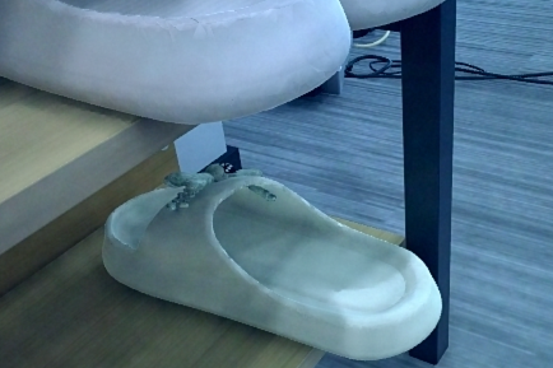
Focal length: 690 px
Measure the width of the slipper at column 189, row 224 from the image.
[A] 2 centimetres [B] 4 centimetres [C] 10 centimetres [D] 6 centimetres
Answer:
[C] 10 centimetres
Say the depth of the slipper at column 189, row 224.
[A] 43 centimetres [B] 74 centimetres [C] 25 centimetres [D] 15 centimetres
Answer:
[A] 43 centimetres
